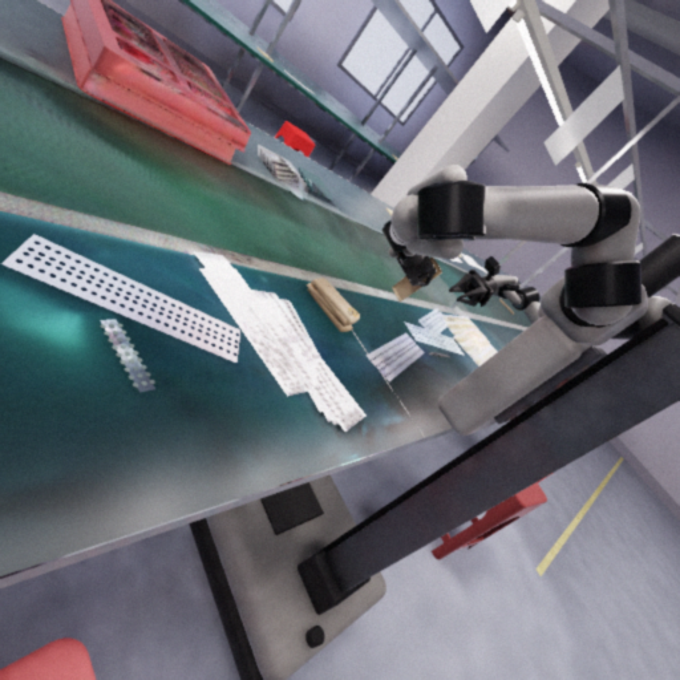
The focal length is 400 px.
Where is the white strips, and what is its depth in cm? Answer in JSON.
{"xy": [243, 292], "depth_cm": 74.2}
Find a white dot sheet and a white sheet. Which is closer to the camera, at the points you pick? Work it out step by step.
White dot sheet: at (156, 307), depth ~ 57.3 cm
White sheet: at (400, 349), depth ~ 103.9 cm
Depths: 57.3 < 103.9
Closer: white dot sheet
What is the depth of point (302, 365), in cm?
69.4
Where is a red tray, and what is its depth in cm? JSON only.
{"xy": [203, 142], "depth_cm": 108.1}
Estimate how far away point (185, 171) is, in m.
0.947
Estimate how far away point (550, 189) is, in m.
0.520
